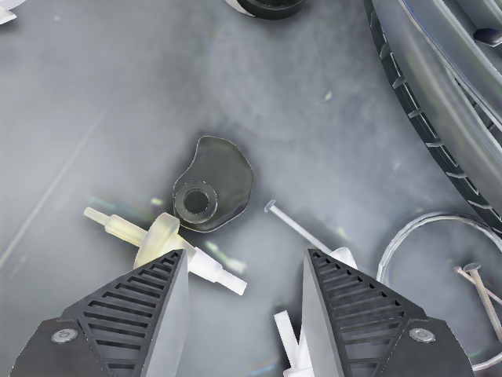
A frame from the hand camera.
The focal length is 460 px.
Q: How far must you still advance to be level with the thin white rod at (281, 215)?
1: 2 cm
2: 6 cm
3: 11 cm
4: 3 cm
A: 2: 6 cm
Q: How far away is the small black cap from the hand's fingertips?
1: 7 cm
2: 26 cm
3: 13 cm
4: 3 cm
A: 1: 7 cm
Q: Follow the gripper's pointing line: does it get within 4 cm of point (380, 170)?
1: No
2: Yes
A: 1: No
Q: You're trying to reach the yellow disc. Move left or right?
1: right
2: left
A: 2: left
Q: tool tip to point (234, 27), in tool frame
1: left: 1 cm, up: 9 cm, forward: 10 cm
2: left: 1 cm, down: 9 cm, forward: 10 cm
A: 1: left: 1 cm, up: 9 cm, forward: 10 cm
